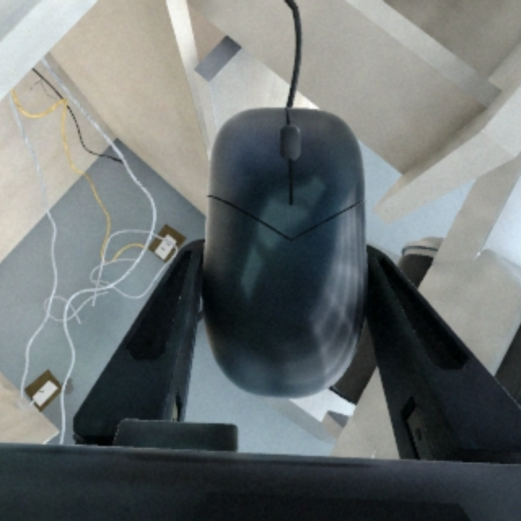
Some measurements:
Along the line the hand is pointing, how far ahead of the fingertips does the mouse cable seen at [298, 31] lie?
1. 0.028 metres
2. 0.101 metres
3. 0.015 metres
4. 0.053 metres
4.

